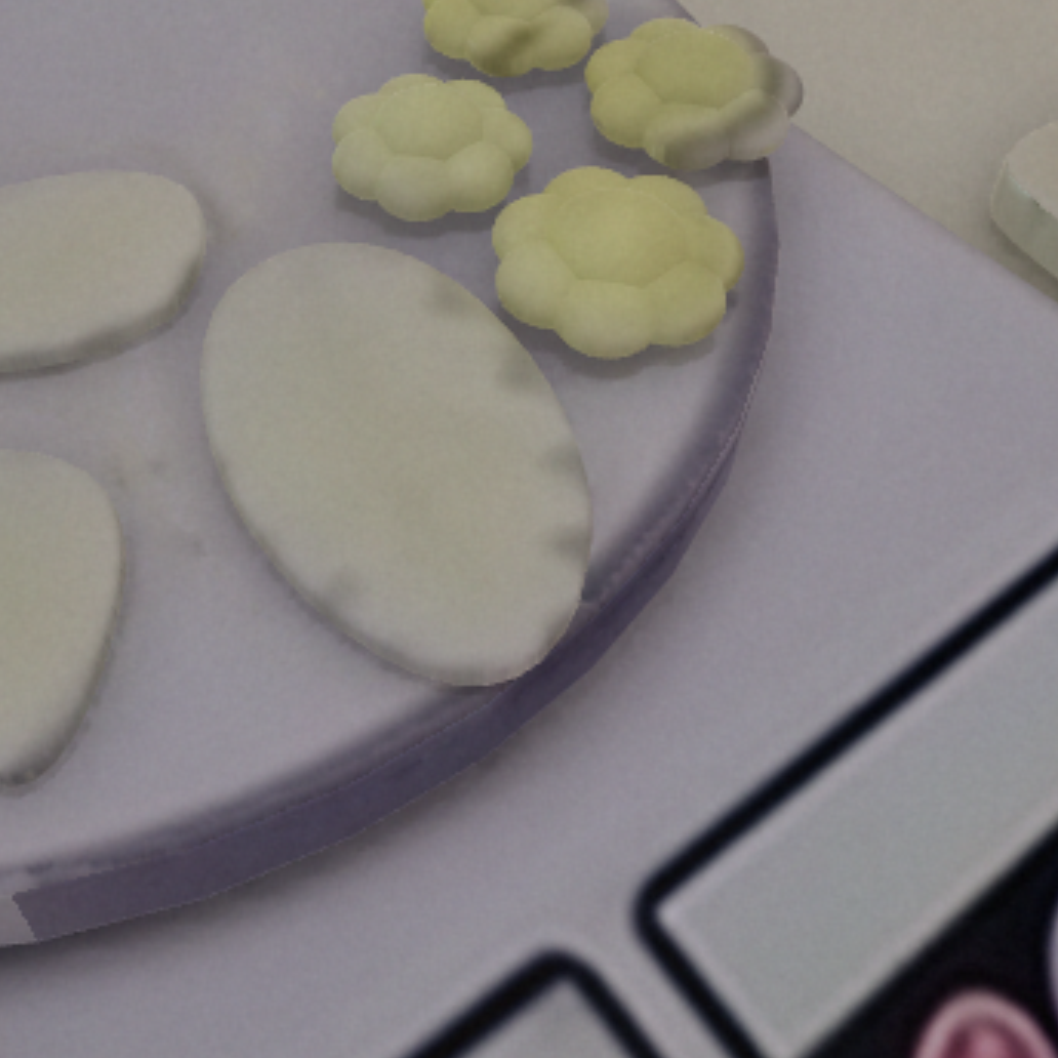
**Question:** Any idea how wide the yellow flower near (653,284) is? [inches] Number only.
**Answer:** 0.8

